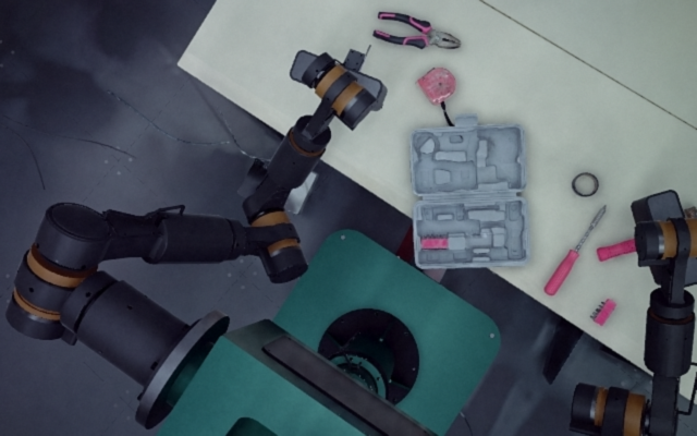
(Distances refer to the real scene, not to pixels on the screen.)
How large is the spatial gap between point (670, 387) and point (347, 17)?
812mm

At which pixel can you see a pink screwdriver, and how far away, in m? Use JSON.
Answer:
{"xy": [549, 290], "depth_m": 1.231}

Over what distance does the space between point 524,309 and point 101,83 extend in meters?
1.38

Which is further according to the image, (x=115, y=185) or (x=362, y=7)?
(x=115, y=185)

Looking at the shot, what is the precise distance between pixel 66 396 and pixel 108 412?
133mm

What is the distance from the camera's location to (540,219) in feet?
4.15

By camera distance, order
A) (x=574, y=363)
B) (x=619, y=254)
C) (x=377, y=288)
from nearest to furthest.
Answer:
(x=619, y=254), (x=377, y=288), (x=574, y=363)

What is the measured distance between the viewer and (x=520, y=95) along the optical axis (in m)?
1.28

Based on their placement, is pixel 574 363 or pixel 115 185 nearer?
pixel 574 363

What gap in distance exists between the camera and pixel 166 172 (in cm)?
211.6

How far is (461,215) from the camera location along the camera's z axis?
1.27 m

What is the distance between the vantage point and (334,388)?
88.4 cm

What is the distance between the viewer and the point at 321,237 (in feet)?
6.75

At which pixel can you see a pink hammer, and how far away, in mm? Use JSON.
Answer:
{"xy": [611, 249], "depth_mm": 1234}

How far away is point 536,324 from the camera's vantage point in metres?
1.98

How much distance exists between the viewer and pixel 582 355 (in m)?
1.96

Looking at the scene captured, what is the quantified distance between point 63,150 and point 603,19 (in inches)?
61.79

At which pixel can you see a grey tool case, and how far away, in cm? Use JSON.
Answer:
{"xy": [484, 230], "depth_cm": 126.0}

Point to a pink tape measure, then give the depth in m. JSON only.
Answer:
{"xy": [440, 88], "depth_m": 1.278}

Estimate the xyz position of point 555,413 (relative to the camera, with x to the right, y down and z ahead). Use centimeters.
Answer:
(55.9, 52.7, 195.9)

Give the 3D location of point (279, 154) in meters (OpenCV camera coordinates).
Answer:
(-0.102, -0.094, 1.075)
